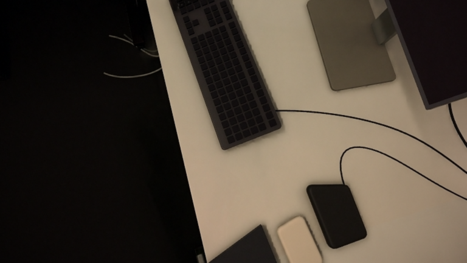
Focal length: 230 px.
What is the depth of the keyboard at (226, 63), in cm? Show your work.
Real size: about 14.4 cm
Edge pixels: (195, 75), (252, 55)
Apparent size = sqrt((252 - 195)^2 + (75 - 55)^2) = 60 px
Distance = focal length * real size / apparent size = 230 * 14.4 / 60 = 55.2 cm
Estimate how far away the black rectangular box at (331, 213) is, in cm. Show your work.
Real size: about 8.7 cm
Edge pixels: (317, 219), (355, 204)
Apparent size = sqrt((355 - 317)^2 + (219 - 204)^2) = 41 px
Distance = focal length * real size / apparent size = 230 * 8.7 / 41 = 48.8 cm
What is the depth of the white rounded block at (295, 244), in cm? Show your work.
Real size: about 6.5 cm
Edge pixels: (284, 250), (313, 237)
Apparent size = sqrt((313 - 284)^2 + (250 - 237)^2) = 32 px
Distance = focal length * real size / apparent size = 230 * 6.5 / 32 = 46.7 cm
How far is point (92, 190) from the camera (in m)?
1.32
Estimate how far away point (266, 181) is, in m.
0.52
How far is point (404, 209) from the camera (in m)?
0.52
